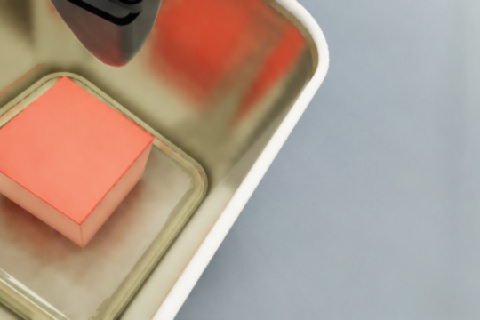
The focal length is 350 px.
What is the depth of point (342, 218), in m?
0.15
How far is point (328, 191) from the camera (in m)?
0.15
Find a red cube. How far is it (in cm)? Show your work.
Pixel: (80, 151)
Endpoints: (11, 119), (124, 198)
Apparent size = √((124 - 11)² + (198 - 119)²) = 138 px
Physical size ≈ 3.7 cm
Depth = focal length × physical size / apparent size = 350 × 3.7 / 138 = 9.4 cm
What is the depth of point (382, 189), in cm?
16.4
